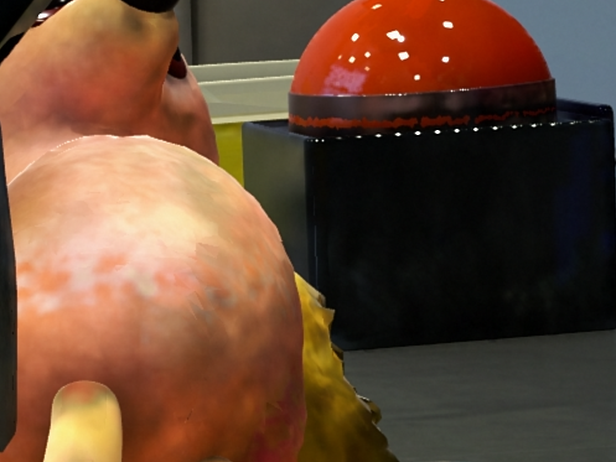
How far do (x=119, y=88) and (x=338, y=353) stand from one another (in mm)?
87

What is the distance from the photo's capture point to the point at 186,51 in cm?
176.1

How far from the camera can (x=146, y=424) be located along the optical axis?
0.660 metres

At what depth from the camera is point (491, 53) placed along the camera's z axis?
1.133 metres

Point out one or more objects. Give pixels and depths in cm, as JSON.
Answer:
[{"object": "black box", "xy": [420, 148], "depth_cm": 111.9}]

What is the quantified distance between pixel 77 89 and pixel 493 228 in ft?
1.354

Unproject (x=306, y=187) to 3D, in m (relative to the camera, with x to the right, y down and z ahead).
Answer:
(0.000, -0.014, 1.114)

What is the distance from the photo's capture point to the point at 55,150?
70.8cm

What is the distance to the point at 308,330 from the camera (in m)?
0.753

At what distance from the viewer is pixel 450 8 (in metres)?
1.141

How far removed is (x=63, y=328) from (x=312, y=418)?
0.097 meters

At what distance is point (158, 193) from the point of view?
2.243 ft

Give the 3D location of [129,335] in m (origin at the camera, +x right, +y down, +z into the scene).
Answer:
(-0.035, 0.020, 0.660)

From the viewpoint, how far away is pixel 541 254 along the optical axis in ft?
3.715
